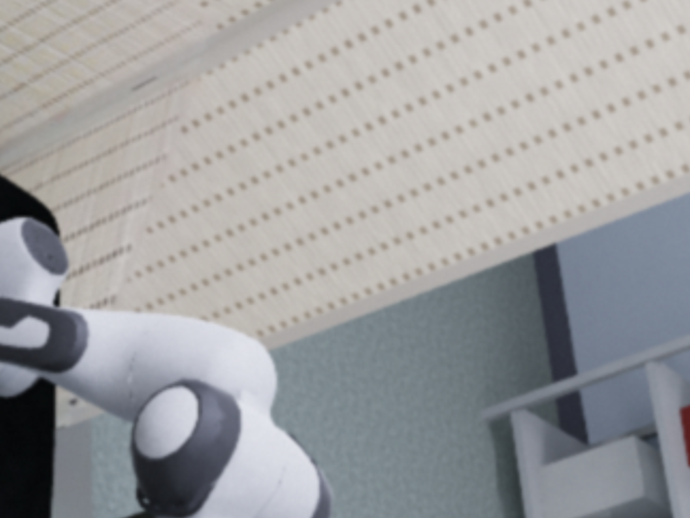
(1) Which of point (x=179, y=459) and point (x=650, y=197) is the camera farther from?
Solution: Ranking point (x=179, y=459) and point (x=650, y=197) by depth, the farther comes out as point (x=650, y=197).
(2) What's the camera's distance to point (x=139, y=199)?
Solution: The photo places point (x=139, y=199) at a depth of 9.4 feet.
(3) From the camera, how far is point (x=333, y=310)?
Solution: The estimated depth of point (x=333, y=310) from the camera is 9.6 feet.
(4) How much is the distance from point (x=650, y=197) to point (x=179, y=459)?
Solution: From point (x=650, y=197) to point (x=179, y=459) it is 4.3 feet.
